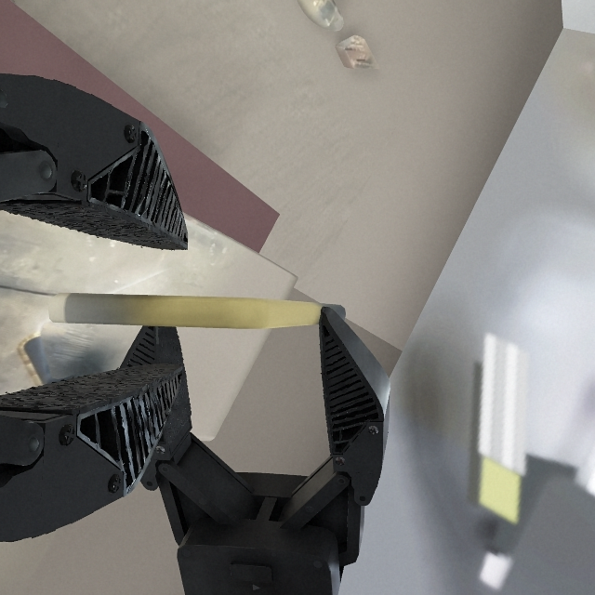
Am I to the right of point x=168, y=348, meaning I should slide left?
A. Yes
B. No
A
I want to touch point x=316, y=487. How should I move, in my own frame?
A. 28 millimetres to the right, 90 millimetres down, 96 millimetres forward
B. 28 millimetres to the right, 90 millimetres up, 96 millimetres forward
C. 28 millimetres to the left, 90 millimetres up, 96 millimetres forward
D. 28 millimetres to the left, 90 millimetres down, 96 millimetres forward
A
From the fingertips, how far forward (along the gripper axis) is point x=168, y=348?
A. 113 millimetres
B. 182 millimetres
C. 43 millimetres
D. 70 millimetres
D
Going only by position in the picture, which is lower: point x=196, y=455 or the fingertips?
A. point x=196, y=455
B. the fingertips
A
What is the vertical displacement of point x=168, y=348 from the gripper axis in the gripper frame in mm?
19 millimetres down
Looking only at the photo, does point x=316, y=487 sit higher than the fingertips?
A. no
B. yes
A
